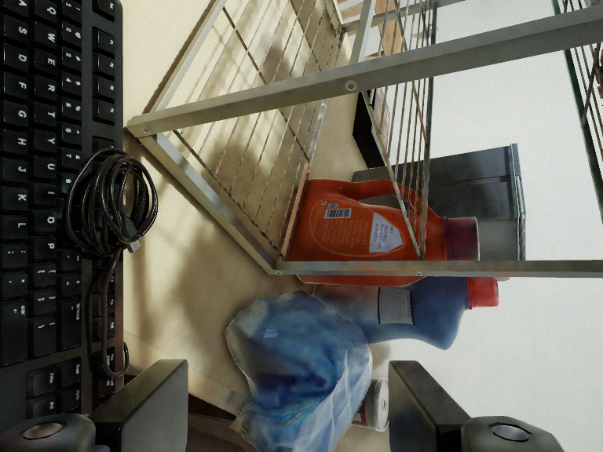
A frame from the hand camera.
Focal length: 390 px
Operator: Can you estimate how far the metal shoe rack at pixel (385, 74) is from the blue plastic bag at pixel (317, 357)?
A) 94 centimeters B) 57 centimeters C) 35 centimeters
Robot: C) 35 centimeters
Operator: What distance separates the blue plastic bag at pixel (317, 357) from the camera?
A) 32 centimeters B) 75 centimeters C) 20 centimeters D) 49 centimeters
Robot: D) 49 centimeters
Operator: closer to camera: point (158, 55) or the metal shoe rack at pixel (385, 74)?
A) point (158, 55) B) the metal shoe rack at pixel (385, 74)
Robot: B) the metal shoe rack at pixel (385, 74)
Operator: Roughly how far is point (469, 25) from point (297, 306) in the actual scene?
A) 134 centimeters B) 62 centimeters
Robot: A) 134 centimeters
